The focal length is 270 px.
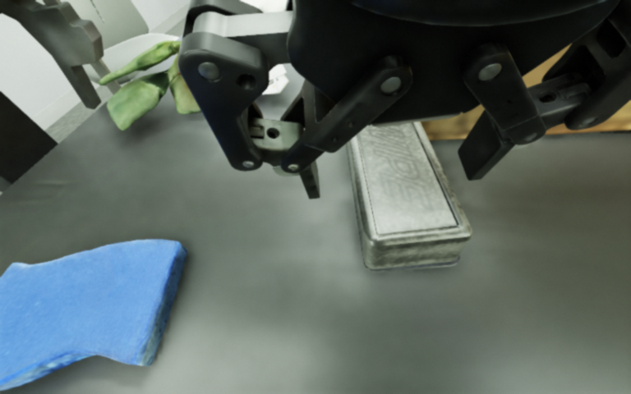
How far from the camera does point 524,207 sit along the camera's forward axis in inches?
6.40

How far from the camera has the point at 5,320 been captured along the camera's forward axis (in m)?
0.147

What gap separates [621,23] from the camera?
71mm

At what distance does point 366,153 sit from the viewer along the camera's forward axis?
17.0cm

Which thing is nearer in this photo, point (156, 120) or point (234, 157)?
point (234, 157)

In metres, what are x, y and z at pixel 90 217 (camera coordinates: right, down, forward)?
(-0.181, 0.016, 0.214)

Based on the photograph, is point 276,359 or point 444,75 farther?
point 276,359

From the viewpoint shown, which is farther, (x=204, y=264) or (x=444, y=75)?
(x=204, y=264)

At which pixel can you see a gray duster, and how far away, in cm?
[401,234], 12.9 cm

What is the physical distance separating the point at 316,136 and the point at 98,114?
371mm

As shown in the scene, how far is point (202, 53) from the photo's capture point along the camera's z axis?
0.218 feet

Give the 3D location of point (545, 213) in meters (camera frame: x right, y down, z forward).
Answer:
(0.137, 0.010, 0.158)

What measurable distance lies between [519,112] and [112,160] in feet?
1.046

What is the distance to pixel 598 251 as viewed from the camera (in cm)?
14.0

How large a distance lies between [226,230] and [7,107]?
1.284 feet

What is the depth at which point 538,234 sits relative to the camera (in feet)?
0.493

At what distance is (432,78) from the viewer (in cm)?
8.1

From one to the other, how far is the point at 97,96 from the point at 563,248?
59.3 centimetres
